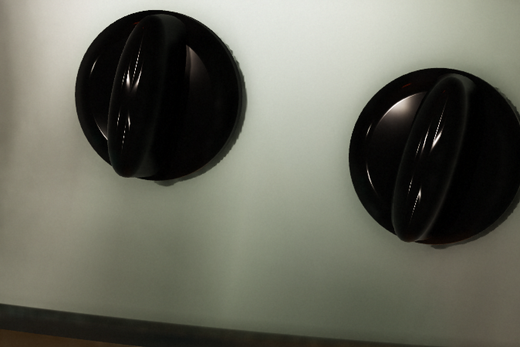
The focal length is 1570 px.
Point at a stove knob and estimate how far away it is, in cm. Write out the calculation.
Position in the image: (453, 124)
Edge pixels: (437, 68), (437, 244)
Apparent size = 244 − 68 = 176 px
Physical size ≈ 4.6 cm
Distance = focal length × physical size / apparent size = 1570 × 4.6 / 176 = 41.0 cm
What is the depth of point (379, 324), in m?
0.424
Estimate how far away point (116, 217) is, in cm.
43.6
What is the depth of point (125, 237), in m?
0.436
